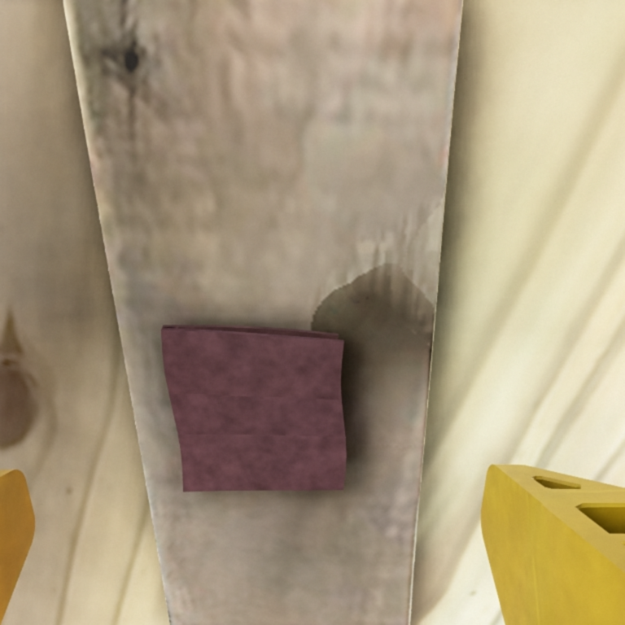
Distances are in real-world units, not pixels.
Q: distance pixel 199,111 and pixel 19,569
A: ~86 millimetres.
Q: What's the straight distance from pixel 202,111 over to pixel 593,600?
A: ~98 millimetres.
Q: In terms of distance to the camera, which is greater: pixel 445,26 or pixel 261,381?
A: Pixel 261,381.
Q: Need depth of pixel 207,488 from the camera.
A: ~142 millimetres.
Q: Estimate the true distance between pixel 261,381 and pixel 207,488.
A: ~33 millimetres.
